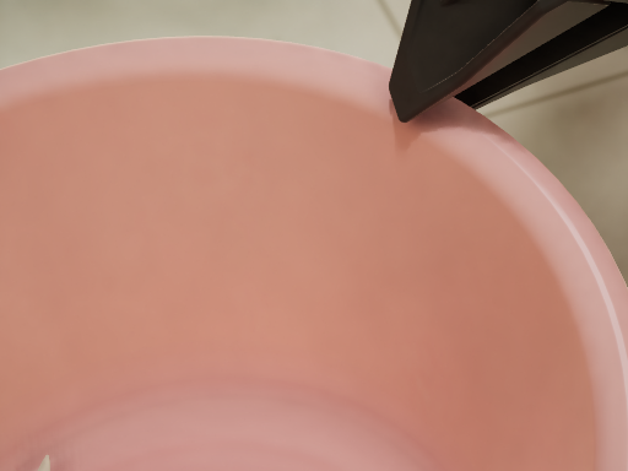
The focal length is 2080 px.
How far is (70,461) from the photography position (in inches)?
27.20

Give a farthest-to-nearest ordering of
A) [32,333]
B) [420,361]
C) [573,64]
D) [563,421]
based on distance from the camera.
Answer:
[32,333] > [420,361] > [573,64] > [563,421]

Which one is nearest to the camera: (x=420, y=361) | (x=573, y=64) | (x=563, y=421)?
(x=563, y=421)

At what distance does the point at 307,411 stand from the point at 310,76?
0.12 meters

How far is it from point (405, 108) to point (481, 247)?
0.146 feet

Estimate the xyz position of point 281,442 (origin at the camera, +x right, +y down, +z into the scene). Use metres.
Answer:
(-0.011, 0.067, 0.676)

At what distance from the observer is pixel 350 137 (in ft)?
2.02

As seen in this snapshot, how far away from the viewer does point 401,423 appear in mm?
655

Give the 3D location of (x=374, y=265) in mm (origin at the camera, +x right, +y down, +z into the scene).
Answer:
(18, 9, 632)

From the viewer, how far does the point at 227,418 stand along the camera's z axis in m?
0.69

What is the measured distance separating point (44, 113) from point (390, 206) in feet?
0.37

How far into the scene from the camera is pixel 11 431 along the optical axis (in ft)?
2.25

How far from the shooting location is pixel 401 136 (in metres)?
0.60

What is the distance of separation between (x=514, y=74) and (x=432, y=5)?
3.1 centimetres

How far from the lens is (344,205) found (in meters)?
0.63

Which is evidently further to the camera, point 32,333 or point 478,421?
point 32,333

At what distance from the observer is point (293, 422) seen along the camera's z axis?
67.9 centimetres

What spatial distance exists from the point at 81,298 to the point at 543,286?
180 mm

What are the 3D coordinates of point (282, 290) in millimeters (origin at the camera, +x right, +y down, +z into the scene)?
(-10, 17, 659)

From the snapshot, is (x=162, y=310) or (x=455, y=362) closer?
(x=455, y=362)

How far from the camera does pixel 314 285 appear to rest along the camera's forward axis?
25.67 inches

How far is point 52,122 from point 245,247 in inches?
2.84

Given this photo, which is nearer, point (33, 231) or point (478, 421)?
point (478, 421)
